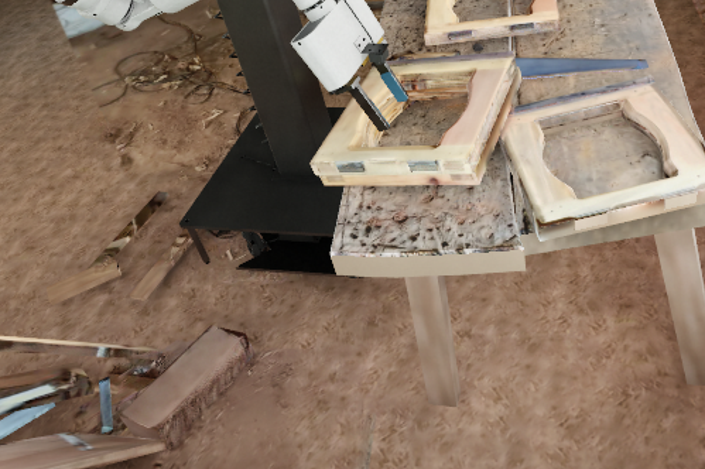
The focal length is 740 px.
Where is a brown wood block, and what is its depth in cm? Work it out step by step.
Pixel: (202, 384)
Endpoints: (169, 364), (209, 403)
Span in pixels = √((209 − 169)² + (403 − 364)²) = 56 px
Real span ≈ 14.4 cm
Depth = focal length × real span ÷ span in pixels = 740 × 14.4 ÷ 56 = 190.3 cm
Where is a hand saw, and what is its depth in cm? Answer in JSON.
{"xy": [575, 65], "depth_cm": 145.6}
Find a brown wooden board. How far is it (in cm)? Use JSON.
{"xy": [57, 451], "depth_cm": 163.1}
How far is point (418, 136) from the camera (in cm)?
135.8
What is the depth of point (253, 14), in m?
1.764
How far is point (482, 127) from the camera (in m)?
1.191
